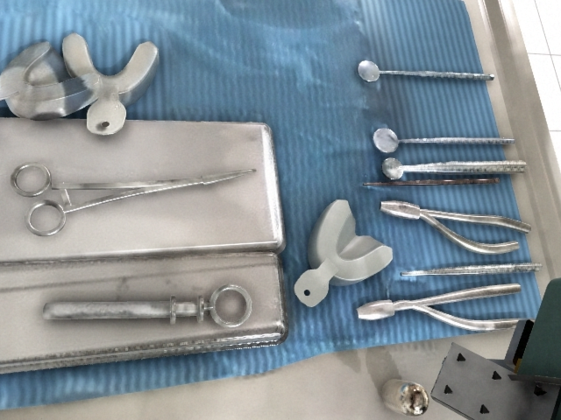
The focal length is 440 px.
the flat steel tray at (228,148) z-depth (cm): 33
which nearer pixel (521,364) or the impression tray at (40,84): pixel (521,364)
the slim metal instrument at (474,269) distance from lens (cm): 37
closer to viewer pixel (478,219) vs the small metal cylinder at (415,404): small metal cylinder at (415,404)
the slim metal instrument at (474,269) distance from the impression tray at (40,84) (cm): 36
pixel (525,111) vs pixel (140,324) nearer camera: pixel (140,324)
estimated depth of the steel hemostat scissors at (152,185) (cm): 31
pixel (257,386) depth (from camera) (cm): 31
